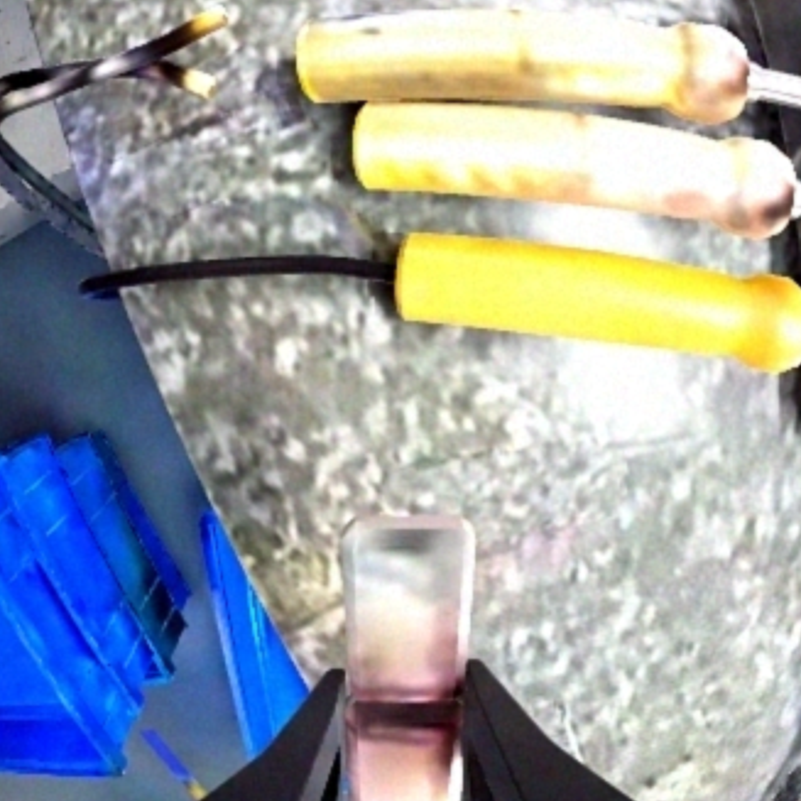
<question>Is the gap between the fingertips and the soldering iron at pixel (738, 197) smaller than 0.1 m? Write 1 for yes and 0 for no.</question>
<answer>0</answer>
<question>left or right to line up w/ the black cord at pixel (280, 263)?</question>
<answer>Left.</answer>
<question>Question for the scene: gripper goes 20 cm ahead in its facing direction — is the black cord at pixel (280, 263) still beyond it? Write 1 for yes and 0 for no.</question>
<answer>0</answer>
